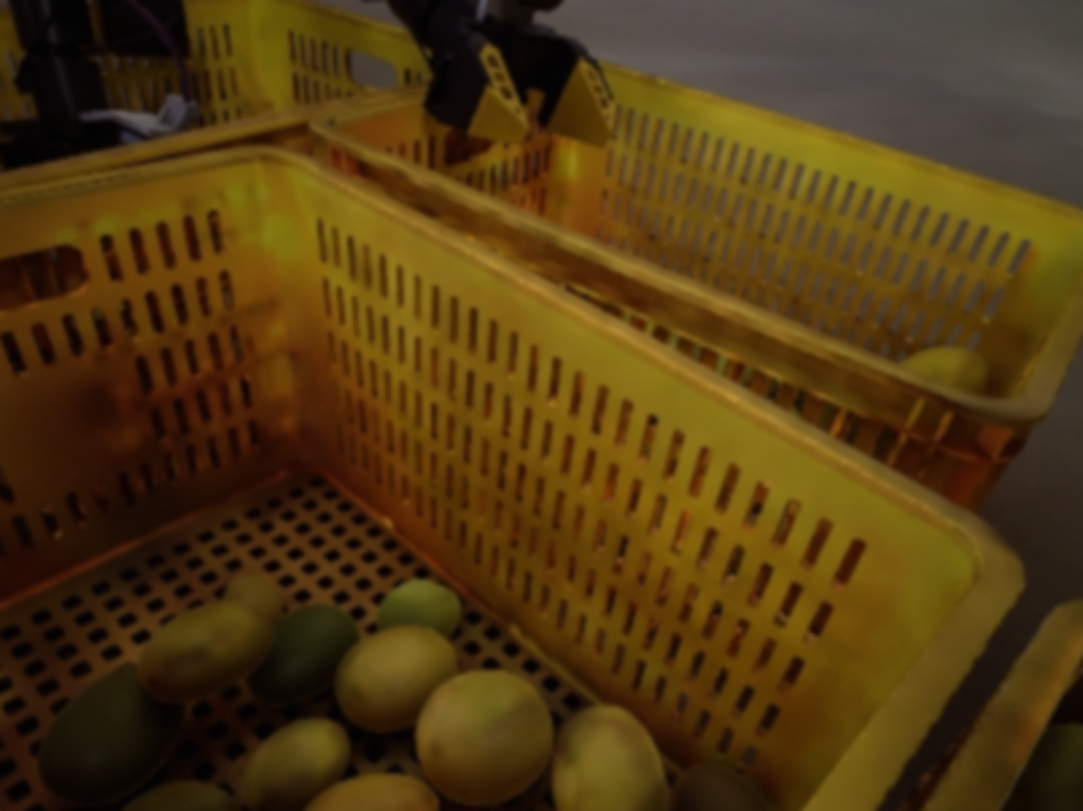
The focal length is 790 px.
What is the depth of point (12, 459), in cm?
47.6
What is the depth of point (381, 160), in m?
0.498
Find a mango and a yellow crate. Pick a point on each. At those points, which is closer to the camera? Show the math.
Mango: pixel (502, 715), depth ≈ 41.9 cm
Yellow crate: pixel (564, 187), depth ≈ 80.8 cm
Comparison: 41.9 < 80.8
Closer: mango
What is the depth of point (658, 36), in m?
2.055
